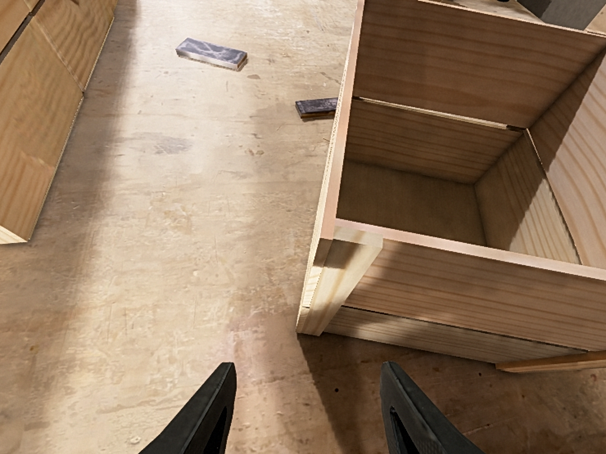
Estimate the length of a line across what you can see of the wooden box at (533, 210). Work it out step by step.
True size ≈ 40.9 cm
Edge pixels: (505, 371), (567, 27)
Size in pixels = sqrt((567 - 505)^2 + (371 - 27)^2) = 350 px
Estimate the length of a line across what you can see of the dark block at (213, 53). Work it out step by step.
True size ≈ 16.0 cm
Edge pixels: (179, 45), (244, 61)
Size in pixels = sqrt((244 - 179)^2 + (61 - 45)^2) = 67 px
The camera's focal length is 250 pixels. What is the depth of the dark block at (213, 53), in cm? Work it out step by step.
Depth = focal length * true size / size in pixels = 250 * 16.0 / 67 = 59.7 cm
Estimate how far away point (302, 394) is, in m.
0.29
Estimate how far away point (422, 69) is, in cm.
33.1
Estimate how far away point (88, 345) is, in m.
0.29
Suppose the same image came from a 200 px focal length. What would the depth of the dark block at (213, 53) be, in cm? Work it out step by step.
Depth = focal length * true size / size in pixels = 200 * 16.0 / 67 = 47.8 cm
